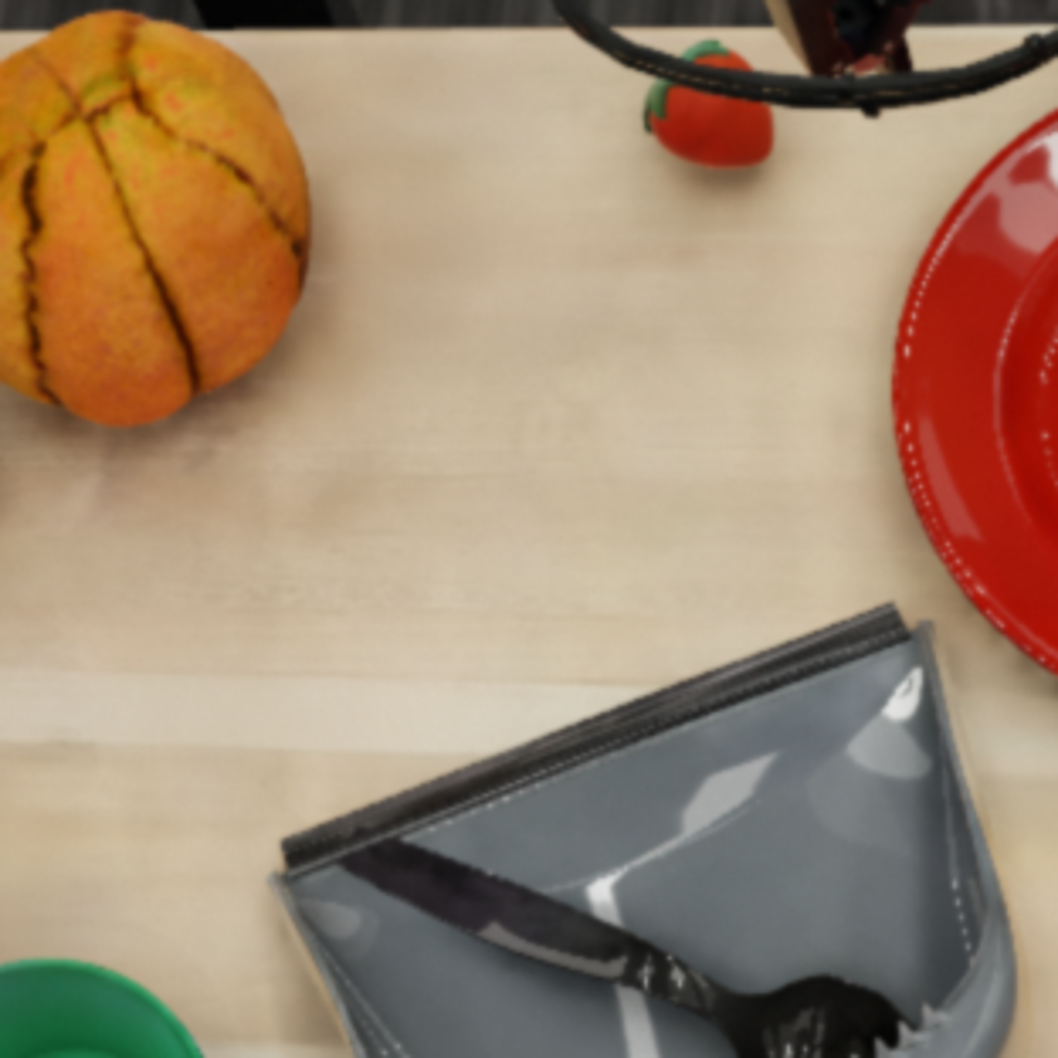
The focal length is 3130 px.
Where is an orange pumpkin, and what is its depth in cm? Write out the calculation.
Pixel: (181, 215)
Edge pixels: (22, 47), (211, 389)
Size in the image = sqrt((211 - 22)^2 + (389 - 47)^2) = 391 px
True size ≈ 13.5 cm
Distance = focal length * true size / size in the image = 3130 * 13.5 / 391 = 108.1 cm
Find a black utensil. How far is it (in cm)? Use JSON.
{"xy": [808, 1042], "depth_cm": 101.9}
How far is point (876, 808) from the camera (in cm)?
104.2
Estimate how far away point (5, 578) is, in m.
1.131
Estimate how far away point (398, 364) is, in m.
1.137
